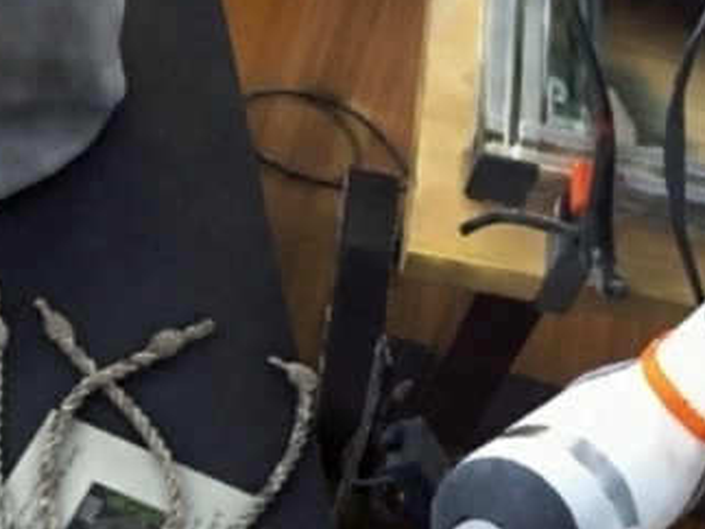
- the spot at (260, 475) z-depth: 843 mm
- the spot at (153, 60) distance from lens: 1078 mm
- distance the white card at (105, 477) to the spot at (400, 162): 943 mm
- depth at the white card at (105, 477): 817 mm
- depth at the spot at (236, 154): 1029 mm
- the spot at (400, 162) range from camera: 1668 mm
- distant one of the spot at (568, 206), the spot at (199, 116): the spot at (199, 116)
